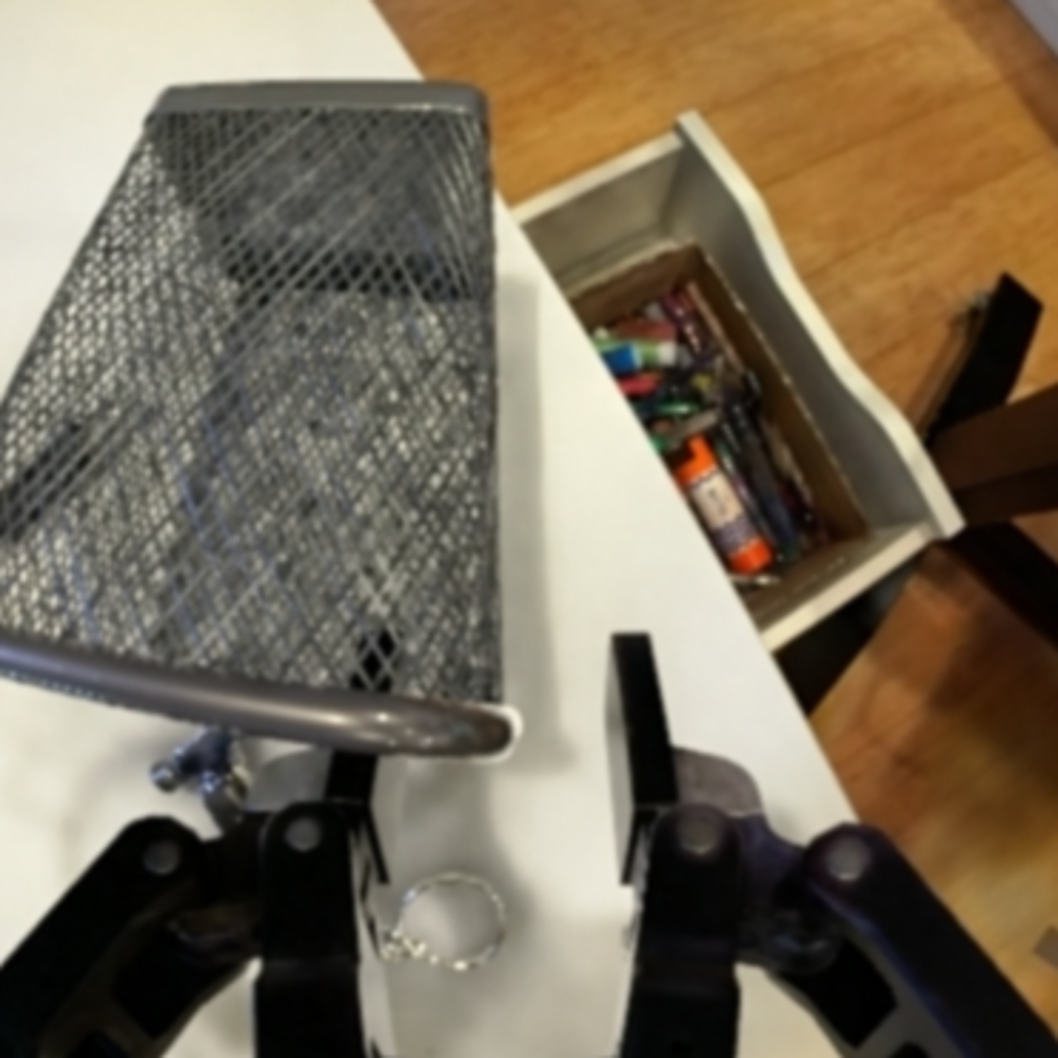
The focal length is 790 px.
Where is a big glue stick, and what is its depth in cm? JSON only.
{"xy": [717, 494], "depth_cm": 50.8}
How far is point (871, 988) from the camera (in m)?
0.083
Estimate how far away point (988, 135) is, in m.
1.001
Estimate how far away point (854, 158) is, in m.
0.991
